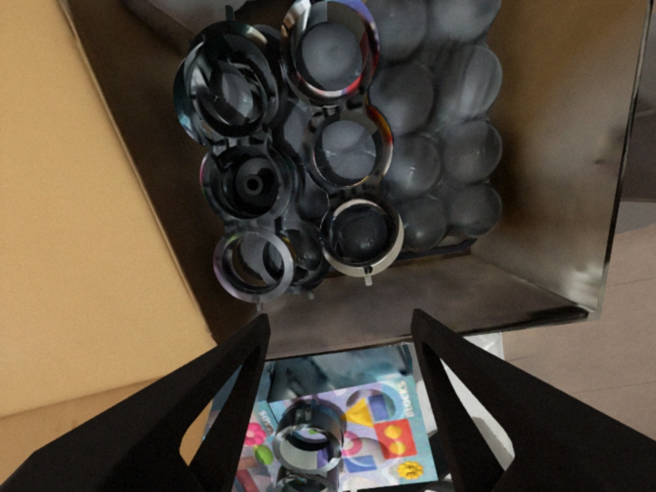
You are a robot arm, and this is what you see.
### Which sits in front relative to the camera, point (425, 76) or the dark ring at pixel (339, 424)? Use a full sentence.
In the comparison between point (425, 76) and the dark ring at pixel (339, 424), the closer to the camera is point (425, 76).

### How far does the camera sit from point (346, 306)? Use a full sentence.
Point (346, 306) is at a depth of 0.205 meters.

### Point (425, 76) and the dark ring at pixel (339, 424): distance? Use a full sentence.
Point (425, 76) and the dark ring at pixel (339, 424) are 0.281 meters apart.

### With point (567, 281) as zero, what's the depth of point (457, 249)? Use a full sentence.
Point (457, 249) sits deeper in the scene than point (567, 281), by 0.065 meters.

